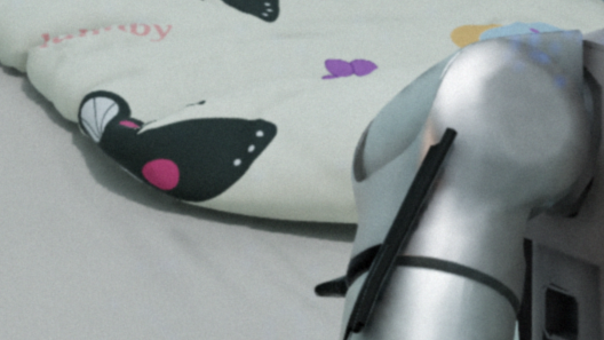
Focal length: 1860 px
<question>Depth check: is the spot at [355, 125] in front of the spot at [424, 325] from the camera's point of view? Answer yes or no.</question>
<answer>no</answer>
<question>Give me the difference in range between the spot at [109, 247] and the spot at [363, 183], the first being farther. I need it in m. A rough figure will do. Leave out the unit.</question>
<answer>0.7</answer>
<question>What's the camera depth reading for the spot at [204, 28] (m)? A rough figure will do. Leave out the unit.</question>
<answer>1.7</answer>
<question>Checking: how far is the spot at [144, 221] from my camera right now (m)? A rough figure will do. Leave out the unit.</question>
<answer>1.5</answer>
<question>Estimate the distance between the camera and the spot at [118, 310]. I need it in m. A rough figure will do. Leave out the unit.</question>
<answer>1.4</answer>
